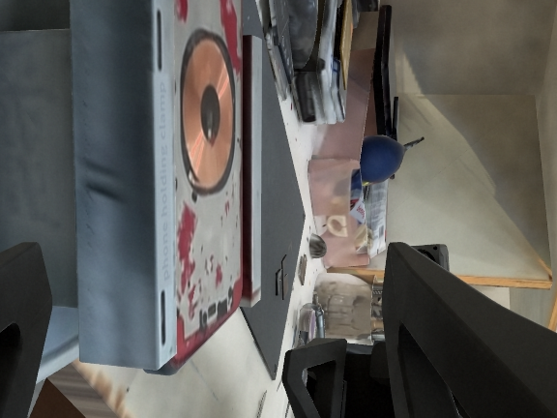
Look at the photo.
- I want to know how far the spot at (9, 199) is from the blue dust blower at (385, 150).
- approx. 59.1 centimeters
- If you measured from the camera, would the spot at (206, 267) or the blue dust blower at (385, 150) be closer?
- the spot at (206, 267)
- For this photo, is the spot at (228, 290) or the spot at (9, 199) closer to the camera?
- the spot at (9, 199)
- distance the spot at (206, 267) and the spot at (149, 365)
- approx. 5.0 centimeters
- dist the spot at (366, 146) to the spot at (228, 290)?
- approx. 52.3 centimeters
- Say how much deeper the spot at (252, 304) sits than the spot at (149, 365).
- approx. 8.6 centimeters
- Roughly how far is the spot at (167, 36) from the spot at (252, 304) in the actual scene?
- approx. 12.2 centimeters
